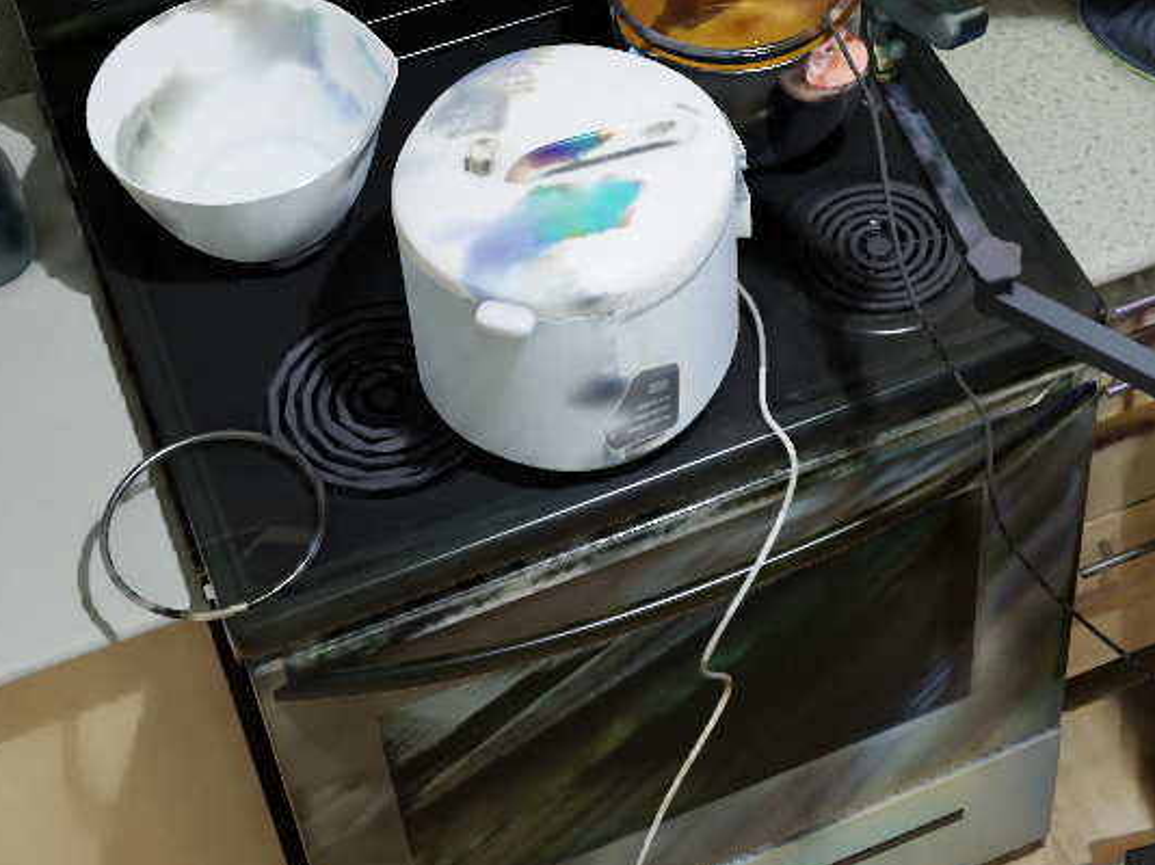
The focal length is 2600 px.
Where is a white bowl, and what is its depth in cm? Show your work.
Location: (234, 91)
Edges: (149, 212), (348, 13)
Apparent size = sqrt((348 - 149)**2 + (212 - 13)**2) = 281 px
Actual size ~ 24.9 cm
Depth = focal length * actual size / apparent size = 2600 * 24.9 / 281 = 230.4 cm
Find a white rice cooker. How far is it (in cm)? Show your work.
Location: (537, 271)
Edges: (554, 469), (575, 45)
Apparent size = sqrt((575 - 554)**2 + (469 - 45)**2) = 425 px
Actual size ~ 33.1 cm
Depth = focal length * actual size / apparent size = 2600 * 33.1 / 425 = 202.5 cm
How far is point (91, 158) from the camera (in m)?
2.316
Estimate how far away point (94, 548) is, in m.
2.093
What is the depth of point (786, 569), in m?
2.121
